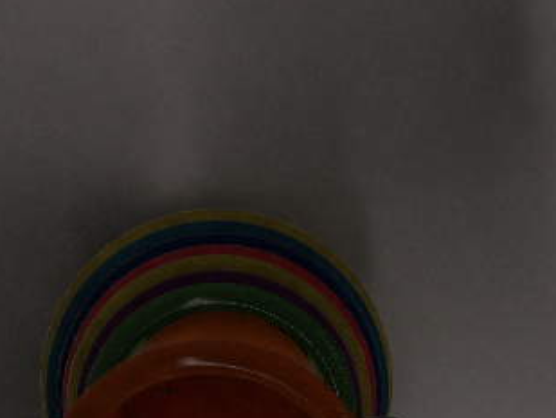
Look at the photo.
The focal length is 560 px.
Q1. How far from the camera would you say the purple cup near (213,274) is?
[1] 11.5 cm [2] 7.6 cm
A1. 1

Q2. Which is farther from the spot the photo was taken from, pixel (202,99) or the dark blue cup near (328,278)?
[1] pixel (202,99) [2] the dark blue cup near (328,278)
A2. 1

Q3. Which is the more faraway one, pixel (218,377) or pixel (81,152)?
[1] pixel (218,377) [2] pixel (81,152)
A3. 2

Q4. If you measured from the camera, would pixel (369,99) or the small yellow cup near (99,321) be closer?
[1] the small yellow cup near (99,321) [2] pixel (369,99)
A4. 1

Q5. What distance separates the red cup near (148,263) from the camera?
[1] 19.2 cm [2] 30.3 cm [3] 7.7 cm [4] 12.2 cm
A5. 4

